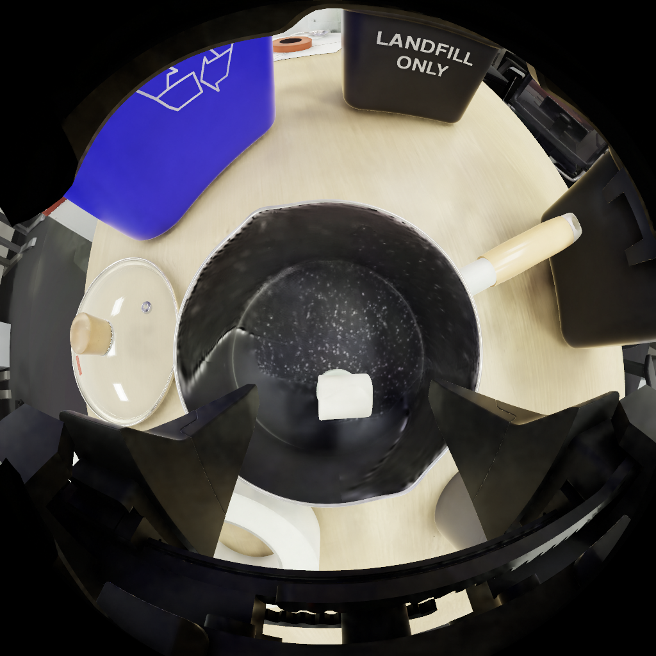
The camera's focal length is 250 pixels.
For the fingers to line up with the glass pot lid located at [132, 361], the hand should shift 17cm to the left.
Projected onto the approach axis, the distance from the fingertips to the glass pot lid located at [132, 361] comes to 6cm.
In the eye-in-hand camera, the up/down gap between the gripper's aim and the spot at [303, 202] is 9cm up.
